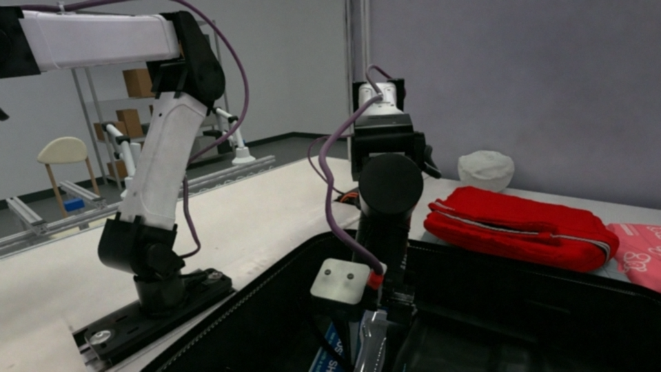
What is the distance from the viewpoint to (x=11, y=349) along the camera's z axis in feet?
1.53

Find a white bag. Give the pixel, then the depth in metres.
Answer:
[489,167], 0.887 metres

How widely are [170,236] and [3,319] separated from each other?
33.1cm

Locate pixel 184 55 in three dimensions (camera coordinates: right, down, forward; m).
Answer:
(-0.203, -0.182, 0.462)

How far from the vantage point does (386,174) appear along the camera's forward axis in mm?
290

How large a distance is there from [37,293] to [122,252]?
1.060 feet

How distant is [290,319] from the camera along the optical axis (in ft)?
1.40

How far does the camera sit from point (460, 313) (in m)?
0.43

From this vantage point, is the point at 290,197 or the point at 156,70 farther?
the point at 290,197

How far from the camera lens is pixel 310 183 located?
3.621ft

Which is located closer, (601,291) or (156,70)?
(601,291)

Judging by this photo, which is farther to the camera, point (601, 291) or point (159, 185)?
point (159, 185)

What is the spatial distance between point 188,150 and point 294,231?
338 millimetres

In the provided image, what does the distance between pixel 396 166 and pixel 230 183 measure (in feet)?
3.17

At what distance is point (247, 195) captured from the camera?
40.36 inches

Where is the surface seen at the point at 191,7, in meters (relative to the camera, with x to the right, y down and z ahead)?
(-0.215, -0.275, 0.511)

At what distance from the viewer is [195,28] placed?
1.530ft

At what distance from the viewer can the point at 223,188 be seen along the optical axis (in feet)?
3.61
